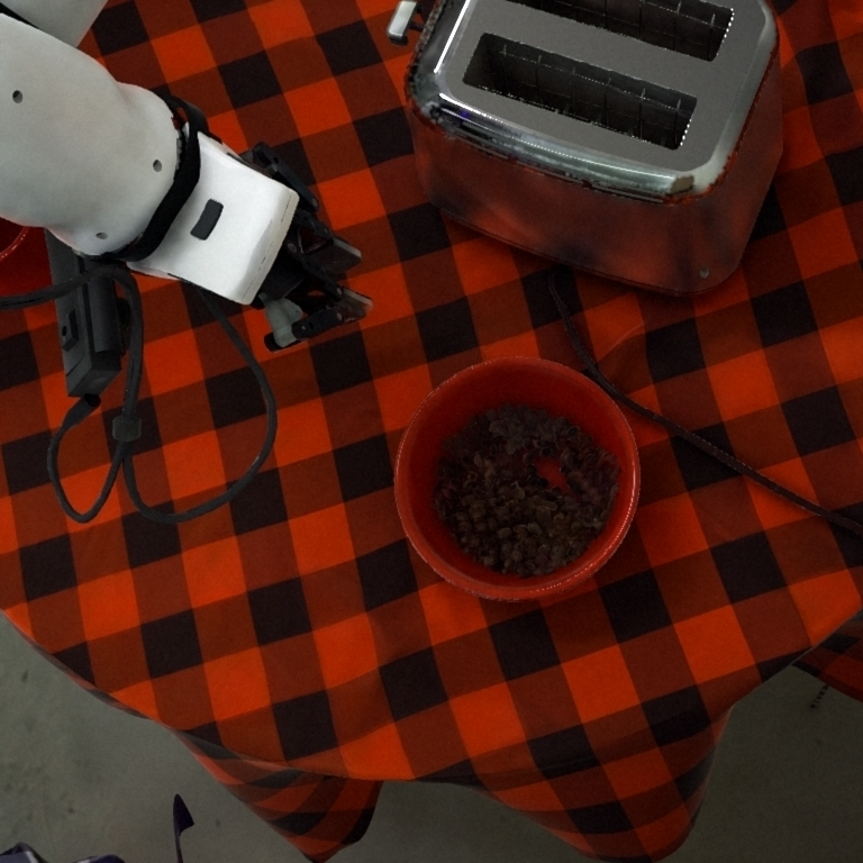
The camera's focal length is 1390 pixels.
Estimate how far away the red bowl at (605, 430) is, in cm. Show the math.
True span ≈ 16.0 cm
Edges: (394, 478), (640, 478)
Apparent span = 640 - 394 = 246 px
Depth = focal length · true span / apparent span = 1390 · 16.0 / 246 = 90.4 cm
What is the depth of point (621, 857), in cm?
102.0
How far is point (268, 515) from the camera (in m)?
0.995
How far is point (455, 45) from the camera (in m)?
0.846
